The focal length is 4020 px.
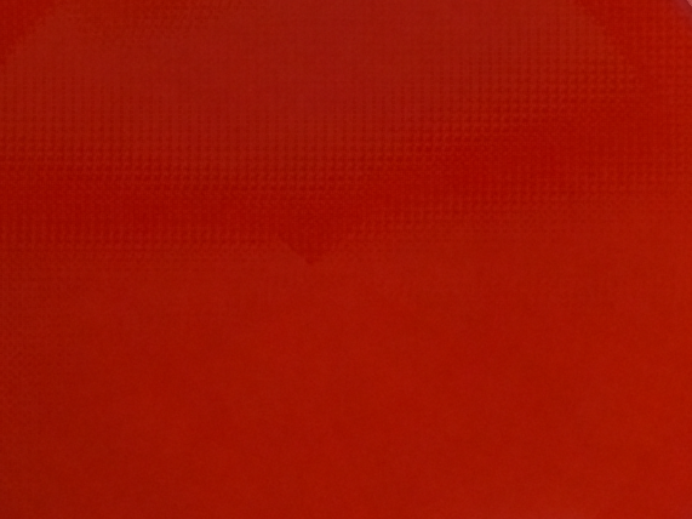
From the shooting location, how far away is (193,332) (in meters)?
0.388

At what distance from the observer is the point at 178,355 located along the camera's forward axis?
15.26 inches

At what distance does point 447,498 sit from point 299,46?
0.049 m

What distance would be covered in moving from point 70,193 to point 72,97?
1.0cm

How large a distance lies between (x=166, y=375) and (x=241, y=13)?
0.126 feet

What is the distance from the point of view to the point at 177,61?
398 millimetres

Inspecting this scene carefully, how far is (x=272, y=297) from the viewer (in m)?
0.389

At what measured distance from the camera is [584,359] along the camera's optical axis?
0.387 meters

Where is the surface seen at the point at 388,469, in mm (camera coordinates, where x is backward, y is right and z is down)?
(-383, 4, 20)

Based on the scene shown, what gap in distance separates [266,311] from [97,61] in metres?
0.031

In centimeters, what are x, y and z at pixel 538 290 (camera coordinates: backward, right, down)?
(-38.9, 1.9, 0.3)

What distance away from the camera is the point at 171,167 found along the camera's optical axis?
0.394 m

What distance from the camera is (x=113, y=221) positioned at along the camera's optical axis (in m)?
0.393

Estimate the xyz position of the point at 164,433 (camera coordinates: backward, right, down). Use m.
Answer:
(-0.385, -0.017, 0.017)

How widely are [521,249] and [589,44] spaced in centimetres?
2.3

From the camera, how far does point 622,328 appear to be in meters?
0.388

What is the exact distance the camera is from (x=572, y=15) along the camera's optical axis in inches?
15.70
